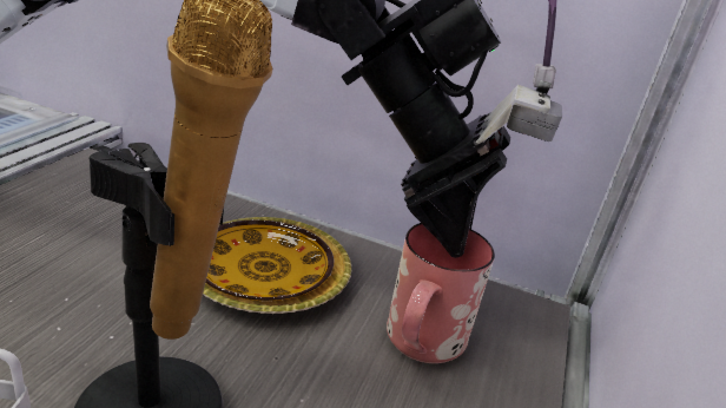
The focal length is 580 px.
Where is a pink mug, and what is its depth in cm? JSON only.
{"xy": [427, 320], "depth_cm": 54.9}
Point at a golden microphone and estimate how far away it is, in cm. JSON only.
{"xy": [220, 70], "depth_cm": 26.8}
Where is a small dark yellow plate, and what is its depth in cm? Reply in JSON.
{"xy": [246, 252], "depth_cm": 65.7}
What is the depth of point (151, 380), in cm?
43.9
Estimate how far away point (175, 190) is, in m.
0.316
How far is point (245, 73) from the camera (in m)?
0.275
